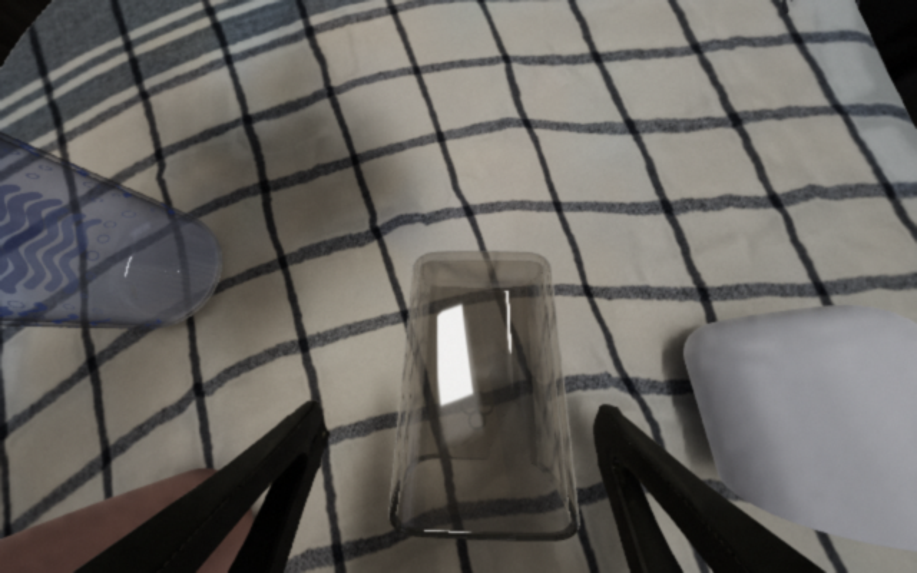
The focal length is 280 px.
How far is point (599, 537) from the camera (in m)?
0.13
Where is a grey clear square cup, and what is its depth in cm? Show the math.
Location: (513, 416)
Opposite edges: (484, 251), (484, 540)
Size in pixels = 540 − 251 = 289 px
Real size ≈ 9.0 cm
Distance from the camera = focal length × real size ÷ size in pixels = 280 × 9.0 ÷ 289 = 8.7 cm
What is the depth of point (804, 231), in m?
0.15
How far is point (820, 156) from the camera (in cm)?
16.2
